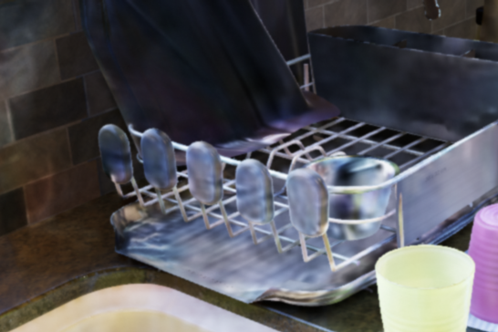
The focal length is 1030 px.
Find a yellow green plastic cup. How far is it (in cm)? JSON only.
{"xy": [425, 281], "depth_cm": 83.6}
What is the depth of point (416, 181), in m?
0.901
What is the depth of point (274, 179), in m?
1.162
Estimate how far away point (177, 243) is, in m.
1.018
